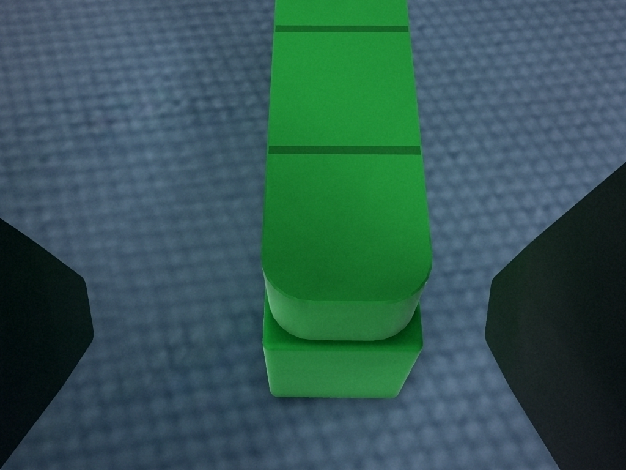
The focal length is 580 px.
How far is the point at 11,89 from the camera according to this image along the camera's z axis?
0.191 meters

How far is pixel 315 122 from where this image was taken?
0.113 metres

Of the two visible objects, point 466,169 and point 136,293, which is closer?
point 136,293

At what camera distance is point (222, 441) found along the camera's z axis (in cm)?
13.9

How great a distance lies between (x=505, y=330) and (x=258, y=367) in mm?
75

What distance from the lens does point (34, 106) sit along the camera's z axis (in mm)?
188

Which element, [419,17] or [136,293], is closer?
[136,293]

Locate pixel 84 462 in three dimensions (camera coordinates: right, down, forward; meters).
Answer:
(-0.054, 0.054, 0.137)

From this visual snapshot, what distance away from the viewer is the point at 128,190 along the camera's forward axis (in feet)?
0.568

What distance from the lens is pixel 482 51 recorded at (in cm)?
20.2

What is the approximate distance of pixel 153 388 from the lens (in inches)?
5.72

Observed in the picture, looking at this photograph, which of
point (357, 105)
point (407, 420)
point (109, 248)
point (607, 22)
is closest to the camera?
point (357, 105)

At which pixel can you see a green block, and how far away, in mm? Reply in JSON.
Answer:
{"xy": [322, 90], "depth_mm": 117}

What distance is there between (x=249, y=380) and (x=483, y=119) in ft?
0.364

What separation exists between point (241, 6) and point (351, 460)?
0.160m

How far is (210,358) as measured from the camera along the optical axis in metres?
0.149

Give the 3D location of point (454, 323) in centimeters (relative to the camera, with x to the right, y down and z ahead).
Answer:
(3.8, 2.4, 15.4)

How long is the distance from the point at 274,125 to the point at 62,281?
0.049m
